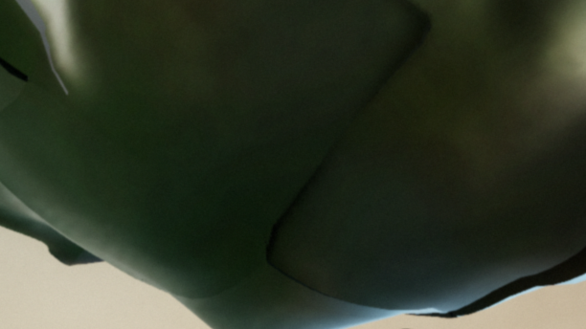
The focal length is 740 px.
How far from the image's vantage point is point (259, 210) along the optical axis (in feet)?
0.72

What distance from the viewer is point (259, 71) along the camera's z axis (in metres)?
0.20

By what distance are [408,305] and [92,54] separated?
140 millimetres

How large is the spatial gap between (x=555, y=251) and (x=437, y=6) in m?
0.10

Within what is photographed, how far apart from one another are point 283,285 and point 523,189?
79mm

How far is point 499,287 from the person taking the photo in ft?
0.87

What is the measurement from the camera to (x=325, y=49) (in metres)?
0.20

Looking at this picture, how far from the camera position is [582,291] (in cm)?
47.4

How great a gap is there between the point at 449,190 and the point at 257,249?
0.06 m

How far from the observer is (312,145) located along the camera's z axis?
21.5cm

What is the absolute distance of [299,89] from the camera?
20.4 cm

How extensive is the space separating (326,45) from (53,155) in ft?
0.31

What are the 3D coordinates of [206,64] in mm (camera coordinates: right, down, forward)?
(-23, -26, 190)

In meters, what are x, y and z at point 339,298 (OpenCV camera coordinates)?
(0.015, 0.044, 0.246)

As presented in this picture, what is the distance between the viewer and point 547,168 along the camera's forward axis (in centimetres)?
22.3

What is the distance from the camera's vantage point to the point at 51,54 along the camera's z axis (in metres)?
0.20

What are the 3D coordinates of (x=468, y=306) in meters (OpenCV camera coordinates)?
(0.065, 0.053, 0.283)
